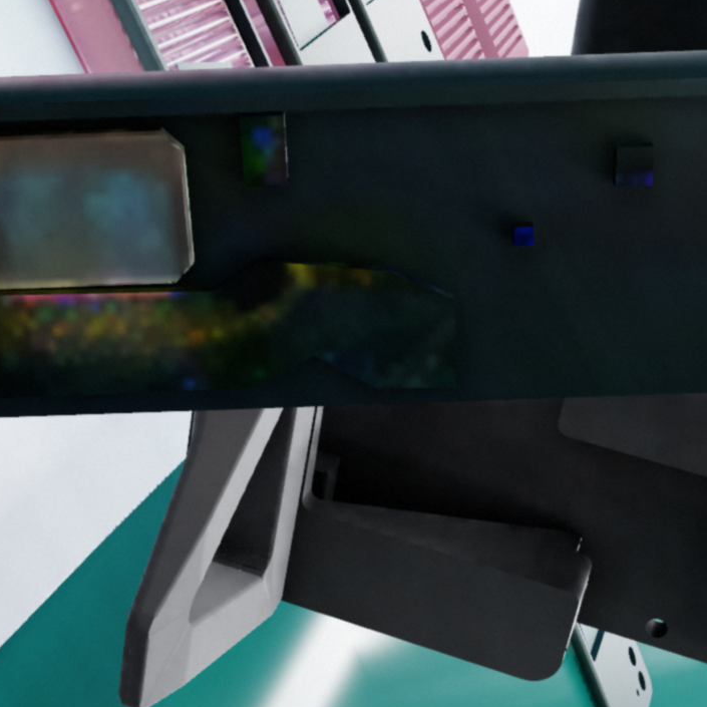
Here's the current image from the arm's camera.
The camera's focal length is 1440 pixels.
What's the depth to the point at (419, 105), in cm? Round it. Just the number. 8
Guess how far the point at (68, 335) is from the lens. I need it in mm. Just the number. 91
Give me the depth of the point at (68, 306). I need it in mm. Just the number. 90
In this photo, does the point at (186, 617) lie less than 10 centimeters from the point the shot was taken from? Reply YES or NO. NO
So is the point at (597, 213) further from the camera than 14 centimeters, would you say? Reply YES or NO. NO
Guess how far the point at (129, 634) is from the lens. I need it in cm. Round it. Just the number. 18
